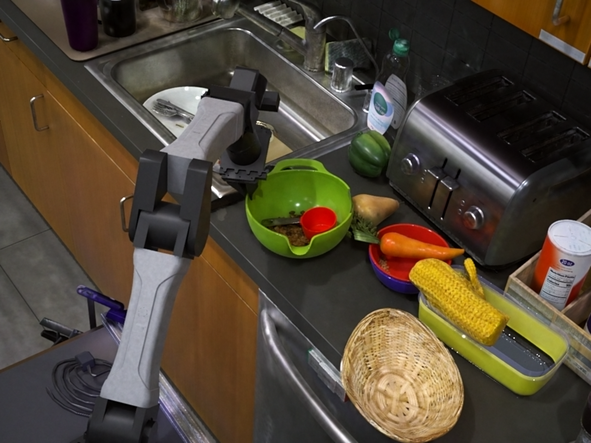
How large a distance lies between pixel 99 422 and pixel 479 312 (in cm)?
56.6

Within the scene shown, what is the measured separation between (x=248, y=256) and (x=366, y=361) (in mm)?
305

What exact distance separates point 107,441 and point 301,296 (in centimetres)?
46.5

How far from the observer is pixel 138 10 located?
2.092 meters

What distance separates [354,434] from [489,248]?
15.11 inches

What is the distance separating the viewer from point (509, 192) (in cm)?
138.0

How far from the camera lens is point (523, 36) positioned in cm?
158.8

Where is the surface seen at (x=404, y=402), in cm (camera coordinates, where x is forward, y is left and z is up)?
(127.5, -16.3, -27.1)

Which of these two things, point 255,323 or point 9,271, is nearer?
point 255,323

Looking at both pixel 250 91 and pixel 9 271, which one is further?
pixel 9 271

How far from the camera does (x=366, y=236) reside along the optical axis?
145.4 centimetres

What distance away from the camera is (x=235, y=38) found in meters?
2.079

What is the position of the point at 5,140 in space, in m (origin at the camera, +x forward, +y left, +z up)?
(2.629, 0.895, 0.252)

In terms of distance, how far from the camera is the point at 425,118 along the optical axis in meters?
1.503

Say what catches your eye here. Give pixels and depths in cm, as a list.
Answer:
- basket [418, 385]: 129.6 cm
- green bowl [310, 188]: 155.7 cm
- green bell pepper [374, 152]: 161.5 cm

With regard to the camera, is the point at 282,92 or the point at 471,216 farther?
the point at 282,92

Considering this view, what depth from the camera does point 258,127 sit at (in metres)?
1.437

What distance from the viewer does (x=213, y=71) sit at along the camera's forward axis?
2111 mm
